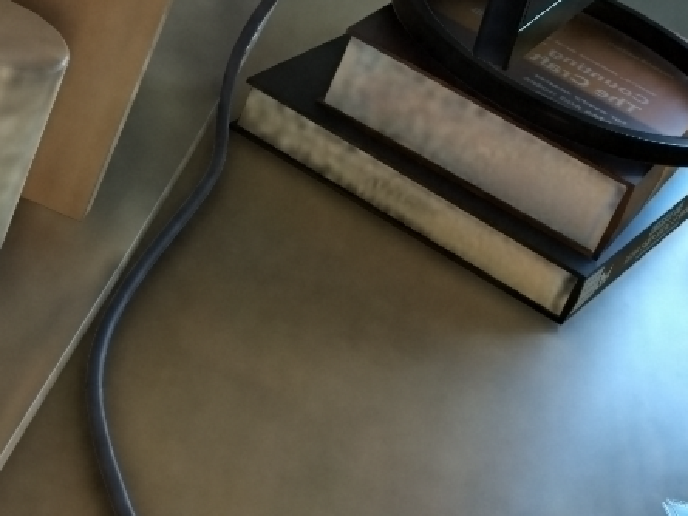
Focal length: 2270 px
Query: need distance the spot at pixel [192, 456] to the book @ [481, 224]
Result: approximately 27.0 centimeters
Query: need distance the spot at pixel [370, 33] to the spot at pixel [548, 411]
Result: approximately 21.8 centimeters
Query: need distance the spot at pixel [427, 95] to the spot at pixel [113, 275]
Result: approximately 23.4 centimeters
Query: need distance the spot at pixel [501, 390] to the spot at pixel [330, 220]
Result: approximately 13.4 centimeters
Query: Find the distance between the book @ [481, 224] and the camera.
Result: approximately 109.0 centimeters
Query: Estimate how far from the lens the spot at pixel [548, 411] is.
Result: approximately 100.8 centimeters
Query: What's the depth of the spot at pixel [427, 95] in this frame?
Result: approximately 109.9 centimeters
Query: Give the depth of the spot at pixel [370, 33] relative to the camera.
Result: approximately 110.7 centimeters
